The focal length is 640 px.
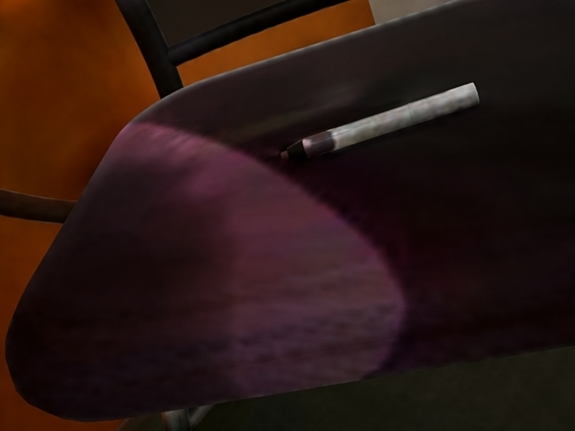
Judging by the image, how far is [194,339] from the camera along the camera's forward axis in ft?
1.102

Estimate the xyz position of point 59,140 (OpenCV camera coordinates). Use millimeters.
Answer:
(-263, -87, 742)

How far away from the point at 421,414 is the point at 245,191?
523 mm

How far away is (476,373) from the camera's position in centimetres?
84.7

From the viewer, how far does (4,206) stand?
52.5 cm

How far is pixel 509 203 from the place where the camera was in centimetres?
32.5

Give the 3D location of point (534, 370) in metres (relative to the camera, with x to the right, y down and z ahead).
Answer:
(0.315, 0.197, 0.820)

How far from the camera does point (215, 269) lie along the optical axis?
37.0 centimetres

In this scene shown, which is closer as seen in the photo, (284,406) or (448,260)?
(448,260)

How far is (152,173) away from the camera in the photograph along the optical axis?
0.502 metres

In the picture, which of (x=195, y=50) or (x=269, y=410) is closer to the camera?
(x=195, y=50)

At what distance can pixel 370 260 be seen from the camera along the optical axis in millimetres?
330

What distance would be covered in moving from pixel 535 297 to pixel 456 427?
56.4 centimetres

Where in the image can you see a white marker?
(338, 141)

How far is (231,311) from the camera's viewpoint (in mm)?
340

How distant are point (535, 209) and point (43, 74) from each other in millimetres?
583

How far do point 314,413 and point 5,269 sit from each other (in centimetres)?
44.6

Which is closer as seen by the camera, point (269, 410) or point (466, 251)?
point (466, 251)
